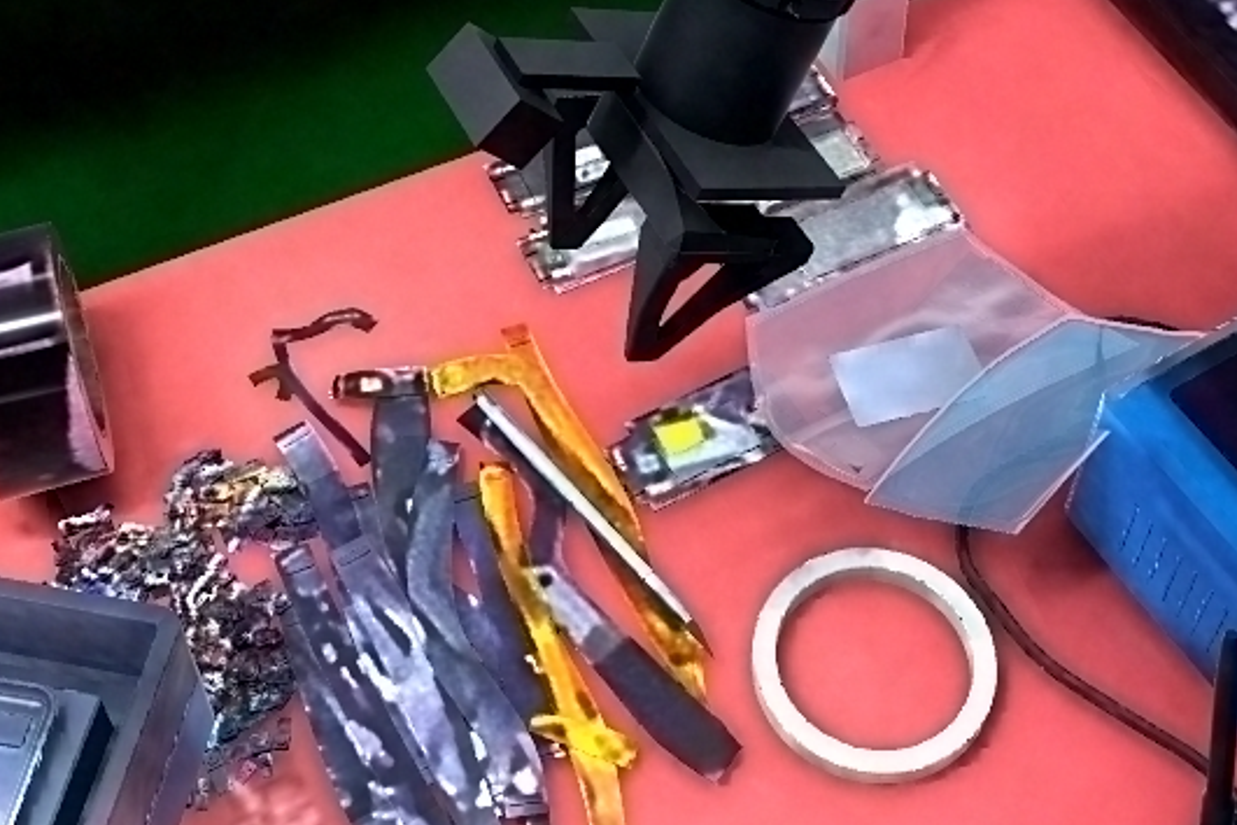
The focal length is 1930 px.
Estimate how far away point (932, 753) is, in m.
0.774
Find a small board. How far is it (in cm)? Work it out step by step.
Position in the image: (655, 446)
Endpoints: (619, 478), (759, 408)
Size in the image = √((759 − 619)² + (478 − 408)²) = 157 px
Physical size ≈ 7.4 cm
Depth = focal length × physical size ÷ size in the image = 1930 × 7.4 ÷ 157 = 91.0 cm
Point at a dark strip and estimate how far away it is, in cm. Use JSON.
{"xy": [329, 730], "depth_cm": 78.9}
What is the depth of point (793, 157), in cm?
68.3
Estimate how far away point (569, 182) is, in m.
0.739
